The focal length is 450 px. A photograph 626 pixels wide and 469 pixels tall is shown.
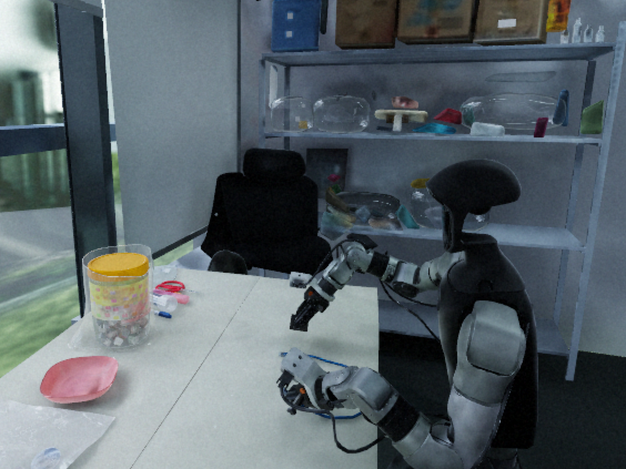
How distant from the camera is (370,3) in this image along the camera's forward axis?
2.111 meters

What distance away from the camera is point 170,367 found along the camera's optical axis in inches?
39.86

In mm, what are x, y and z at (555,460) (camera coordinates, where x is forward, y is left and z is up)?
(1896, -953, -890)

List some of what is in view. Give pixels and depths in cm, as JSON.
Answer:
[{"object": "pink bowl", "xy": [74, 373], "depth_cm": 95.6}]

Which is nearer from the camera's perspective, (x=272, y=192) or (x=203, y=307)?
(x=203, y=307)

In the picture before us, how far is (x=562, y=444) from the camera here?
1990 millimetres

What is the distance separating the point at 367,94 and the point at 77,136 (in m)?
1.635

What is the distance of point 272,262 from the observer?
2.219 m

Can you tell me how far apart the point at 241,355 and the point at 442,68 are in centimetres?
207.3

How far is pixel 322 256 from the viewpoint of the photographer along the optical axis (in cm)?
226.5

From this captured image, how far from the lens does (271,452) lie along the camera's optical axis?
0.789 m

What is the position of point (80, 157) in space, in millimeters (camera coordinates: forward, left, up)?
(1640, 885, 291)

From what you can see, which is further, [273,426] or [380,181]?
[380,181]

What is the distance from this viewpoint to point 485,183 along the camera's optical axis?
68.9 centimetres

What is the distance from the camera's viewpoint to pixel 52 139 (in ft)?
5.278

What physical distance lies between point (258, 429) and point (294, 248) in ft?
4.614

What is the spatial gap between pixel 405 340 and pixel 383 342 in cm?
13.7

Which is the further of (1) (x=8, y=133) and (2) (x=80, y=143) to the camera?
(2) (x=80, y=143)
